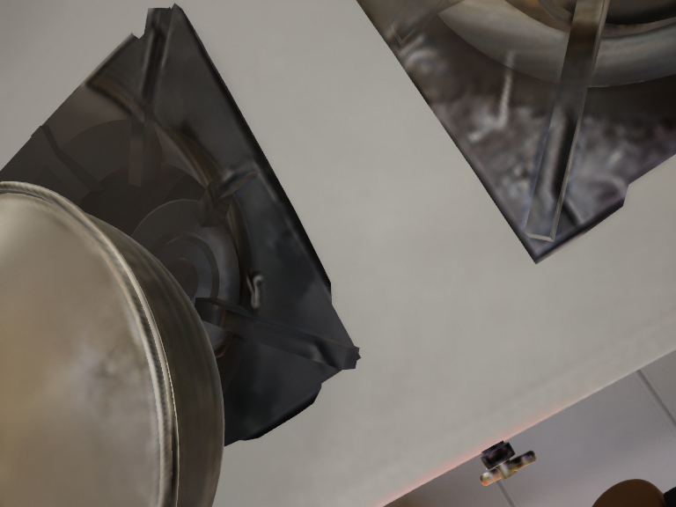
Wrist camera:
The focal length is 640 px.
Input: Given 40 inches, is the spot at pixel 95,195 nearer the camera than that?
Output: Yes.
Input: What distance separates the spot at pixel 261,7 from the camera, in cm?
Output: 42.5 centimeters.
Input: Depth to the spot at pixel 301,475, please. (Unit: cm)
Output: 39.0 centimeters.
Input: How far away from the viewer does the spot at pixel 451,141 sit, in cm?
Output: 35.9 centimeters.
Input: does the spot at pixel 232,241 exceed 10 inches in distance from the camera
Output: Yes.
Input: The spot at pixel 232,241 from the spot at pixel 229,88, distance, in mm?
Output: 123 millimeters.
